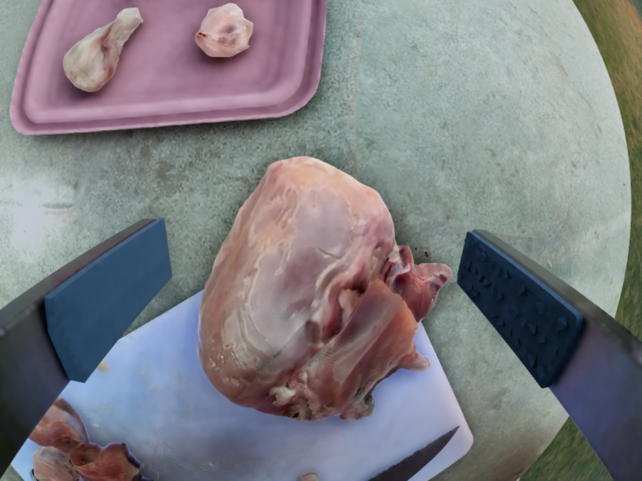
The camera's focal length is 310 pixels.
<question>Could you check which is nearer to the camera, the kitchen knife at (397,470) or point (117,155)?</question>
<answer>point (117,155)</answer>
<question>Could you check which is nearer to the camera, point (390,305) or point (327,206)?</question>
<answer>point (327,206)</answer>
<question>Could you check which is nearer to the camera, point (275,327) or point (291,478)?</question>
<answer>point (275,327)</answer>
<question>Could you check which is nearer to the camera, point (237,227) or point (155,173)?</question>
<answer>point (237,227)</answer>
<question>How far apart are point (275,327) and the kitchen knife at (397,470) in real space, point to point? (in millimeters) Leave out the unit.</question>
<answer>136</answer>
<question>What's the straight distance from point (327,206) over to point (155,173)? (in millimeters) Leave out the unit.</question>
<answer>87</answer>
